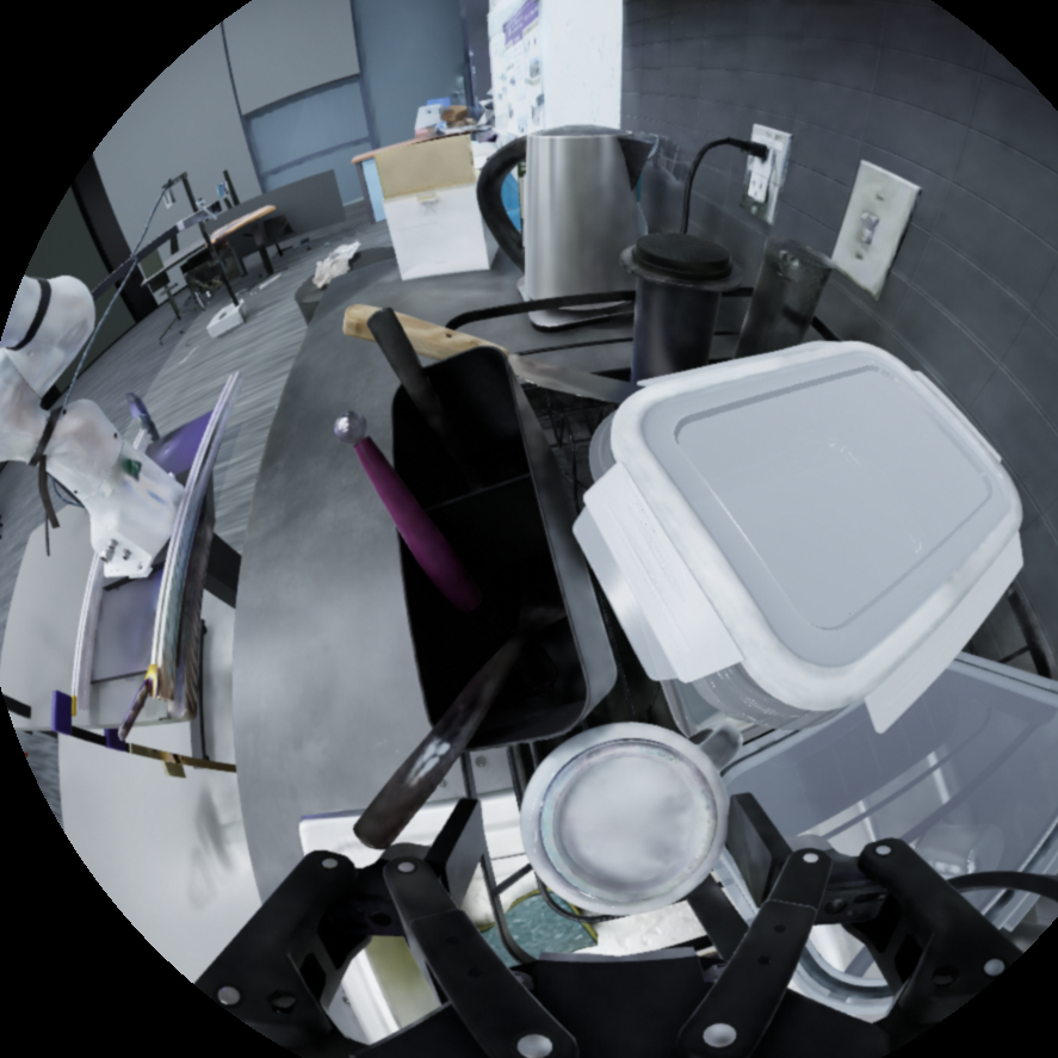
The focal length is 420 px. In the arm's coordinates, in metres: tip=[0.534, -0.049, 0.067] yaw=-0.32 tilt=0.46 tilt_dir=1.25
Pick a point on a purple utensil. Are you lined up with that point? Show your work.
Purple utensil: pixel (439, 556)
Where the gripper would land: (601, 794)
Gap right in the picture ≈ -0.059 m
Gap up in the picture ≈ 0.086 m
Picture right, in the arm's axes = (cos(yaw), sin(yaw)) = (cos(-0.32), sin(-0.32)) = (0.949, -0.315)
Picture up, in the arm's axes = (-sin(yaw), cos(yaw)) = (0.315, 0.949)
Move = gap right × picture right + gap up × picture up = -0.059 × (0.949, -0.315) + 0.086 × (0.315, 0.949) = (-0.029, 0.100) m
Target = tip + move = (0.534, -0.049) + (-0.029, 0.100) = (0.505, 0.051) m
Length of the move = √((-0.029)² + 0.100²) = 0.104 m
Lined up (within 0.02 m)? 0.104 ≥ 0.02, so no
